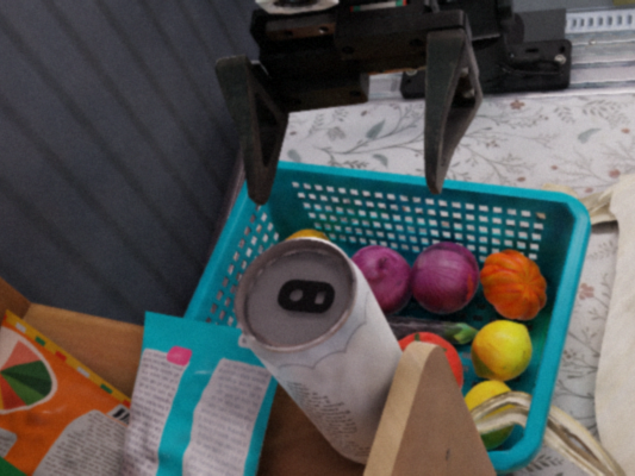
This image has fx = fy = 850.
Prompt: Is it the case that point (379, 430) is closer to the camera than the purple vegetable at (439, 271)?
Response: yes

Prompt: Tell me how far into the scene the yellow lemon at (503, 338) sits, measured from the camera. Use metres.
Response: Looks like 0.770 m.

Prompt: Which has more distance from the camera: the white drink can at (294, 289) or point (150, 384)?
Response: Point (150, 384) is farther.

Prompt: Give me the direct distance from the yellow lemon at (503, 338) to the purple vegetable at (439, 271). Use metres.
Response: About 0.092 m.

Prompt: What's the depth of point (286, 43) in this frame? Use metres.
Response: Roughly 0.482 m.

